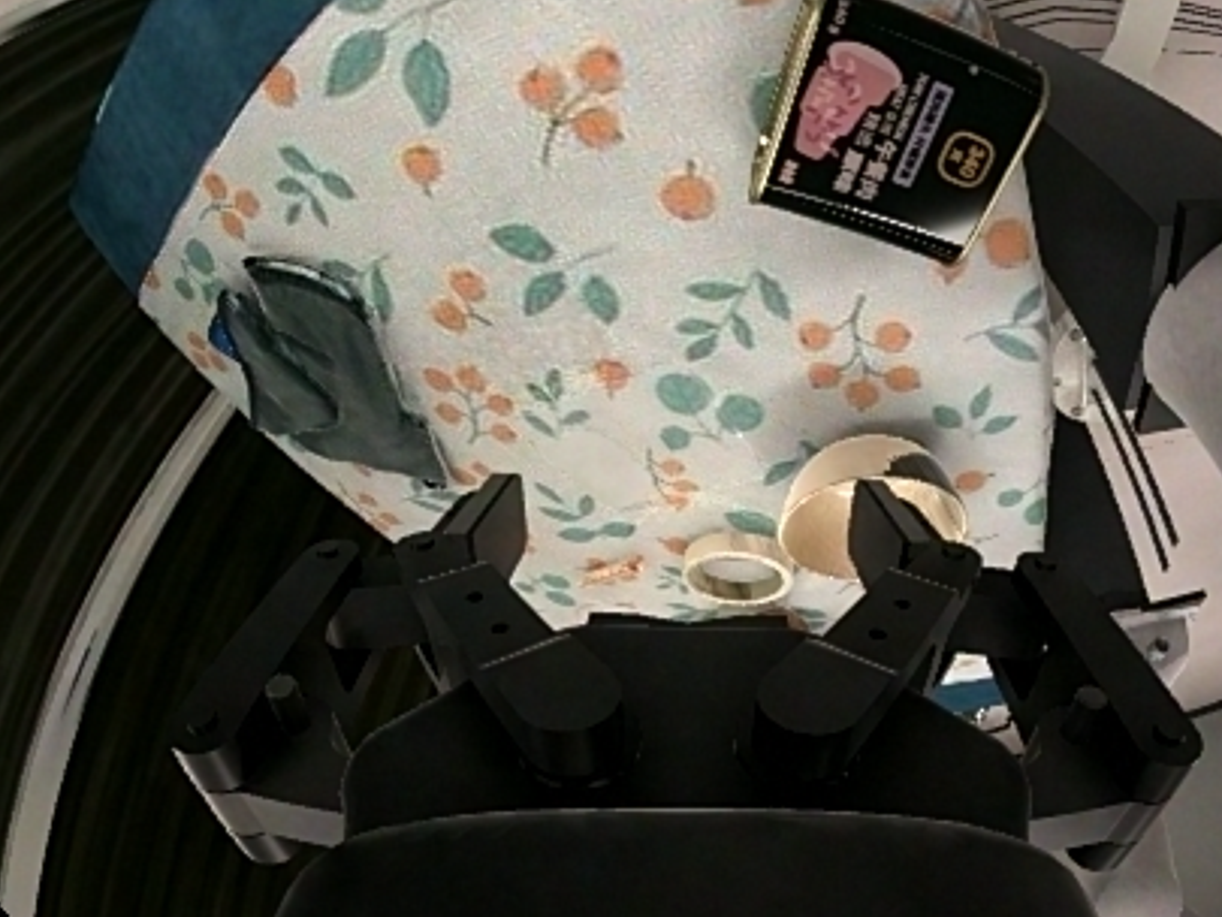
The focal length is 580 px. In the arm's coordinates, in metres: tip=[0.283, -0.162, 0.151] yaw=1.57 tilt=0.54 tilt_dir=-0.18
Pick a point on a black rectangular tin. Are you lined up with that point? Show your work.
Black rectangular tin: pixel (867, 152)
Spot straight below the gripper: (729, 219)
Error right in the image ~ 0.047 m
Error up in the image ~ 0.061 m
Image right, in the arm's axes = (cos(yaw), sin(yaw)) = (cos(1.57), sin(1.57)) = (0.001, 1.000)
Image up, in the arm's axes = (-sin(yaw), cos(yaw)) = (-1.000, 0.001)
Move = error right * image right + error up * image up = 0.047 * (0.001, 1.000) + 0.061 * (-1.000, 0.001) = (-0.061, 0.047) m
Goal = tip + move = (0.283, -0.162) + (-0.061, 0.047) = (0.222, -0.115) m
Length of the move = sqrt((-0.061)**2 + 0.047**2) = 0.077 m
Lined up (within 0.02 m)? 0.077 >= 0.02, so no
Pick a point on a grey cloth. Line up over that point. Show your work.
Grey cloth: pixel (324, 393)
Spot straight below the gripper: (729, 219)
Error right in the image ~ -0.281 m
Error up in the image ~ -0.132 m
Image right, in the arm's axes = (cos(yaw), sin(yaw)) = (cos(1.57), sin(1.57)) = (0.001, 1.000)
Image up, in the arm's axes = (-sin(yaw), cos(yaw)) = (-1.000, 0.001)
Move = error right * image right + error up * image up = -0.281 * (0.001, 1.000) + (-0.132) * (-1.000, 0.001) = (0.132, -0.281) m
Goal = tip + move = (0.283, -0.162) + (0.132, -0.281) = (0.415, -0.443) m
Length of the move = sqrt(0.132**2 + (-0.281)**2) = 0.310 m
Lined up before moving (within 0.02 m)? 0.310 >= 0.02, so no
